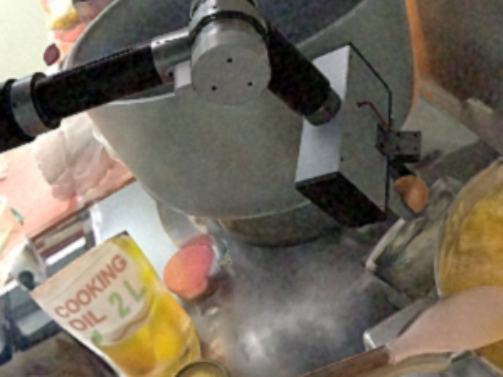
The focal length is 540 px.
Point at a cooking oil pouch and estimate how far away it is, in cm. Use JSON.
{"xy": [120, 313], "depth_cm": 61.7}
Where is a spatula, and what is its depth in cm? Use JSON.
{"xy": [453, 332], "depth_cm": 40.4}
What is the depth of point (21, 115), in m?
0.36
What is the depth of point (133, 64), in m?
0.35
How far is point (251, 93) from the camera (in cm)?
34.4
